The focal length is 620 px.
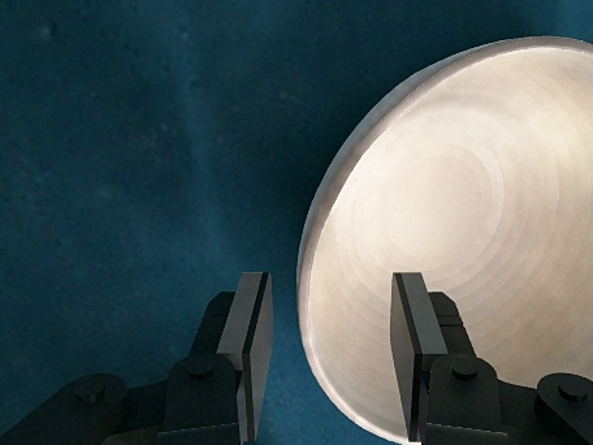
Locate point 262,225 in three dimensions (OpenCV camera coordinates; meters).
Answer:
(-0.011, 0.001, 0.200)

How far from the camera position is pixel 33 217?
0.591 feet

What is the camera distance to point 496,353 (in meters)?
0.210

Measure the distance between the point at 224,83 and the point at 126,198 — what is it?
1.73 inches

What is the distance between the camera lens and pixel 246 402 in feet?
0.416

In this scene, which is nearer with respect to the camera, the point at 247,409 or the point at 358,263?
the point at 247,409

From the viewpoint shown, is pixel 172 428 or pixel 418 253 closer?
pixel 172 428

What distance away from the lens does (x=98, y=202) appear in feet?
0.602

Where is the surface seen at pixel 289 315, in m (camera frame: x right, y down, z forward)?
(-0.002, 0.032, 0.215)

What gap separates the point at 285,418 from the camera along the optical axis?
0.761ft

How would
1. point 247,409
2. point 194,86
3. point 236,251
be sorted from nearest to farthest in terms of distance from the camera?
point 247,409 → point 194,86 → point 236,251

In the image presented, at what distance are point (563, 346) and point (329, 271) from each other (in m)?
0.084

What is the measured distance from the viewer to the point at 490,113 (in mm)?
192

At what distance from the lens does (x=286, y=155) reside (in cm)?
19.3

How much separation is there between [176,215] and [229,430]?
106mm

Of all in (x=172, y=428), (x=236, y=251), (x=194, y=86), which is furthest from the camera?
(x=236, y=251)

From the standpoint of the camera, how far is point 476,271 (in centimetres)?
21.7

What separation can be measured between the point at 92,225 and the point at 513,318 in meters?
0.141

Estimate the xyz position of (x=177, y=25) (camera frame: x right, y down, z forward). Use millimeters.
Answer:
(-32, -54, 171)

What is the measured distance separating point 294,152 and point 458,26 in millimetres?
65

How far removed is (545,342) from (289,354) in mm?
88

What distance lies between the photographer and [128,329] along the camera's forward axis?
0.660 ft

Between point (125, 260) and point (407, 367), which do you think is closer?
point (407, 367)
